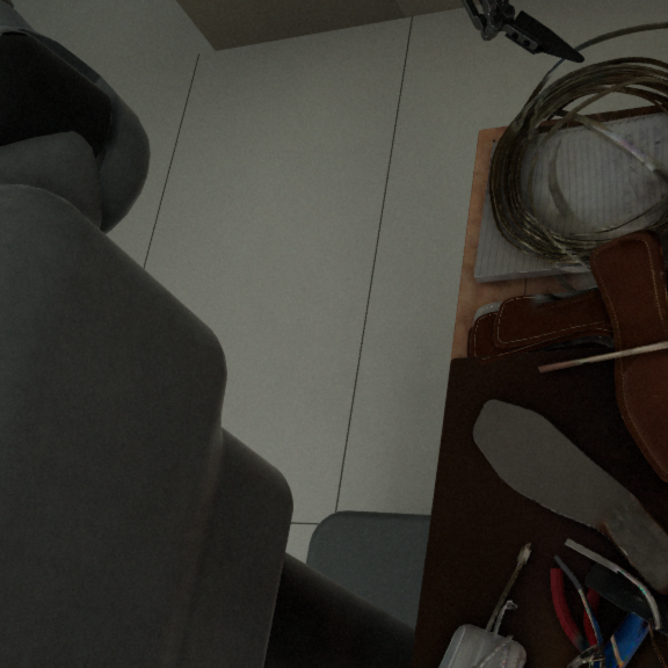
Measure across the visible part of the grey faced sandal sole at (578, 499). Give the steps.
True size ≈ 5.4 cm
Edges: (564, 516), (604, 471)
Size in pixels = √((604 - 564)² + (516 - 471)²) = 60 px
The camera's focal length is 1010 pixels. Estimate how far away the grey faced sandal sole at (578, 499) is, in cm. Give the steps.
Depth = focal length × true size / size in pixels = 1010 × 5.4 / 60 = 90.9 cm
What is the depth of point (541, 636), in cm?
85.1
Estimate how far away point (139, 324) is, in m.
0.570
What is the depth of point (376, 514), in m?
1.599
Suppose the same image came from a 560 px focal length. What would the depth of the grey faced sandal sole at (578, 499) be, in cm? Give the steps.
Depth = focal length × true size / size in pixels = 560 × 5.4 / 60 = 50.4 cm
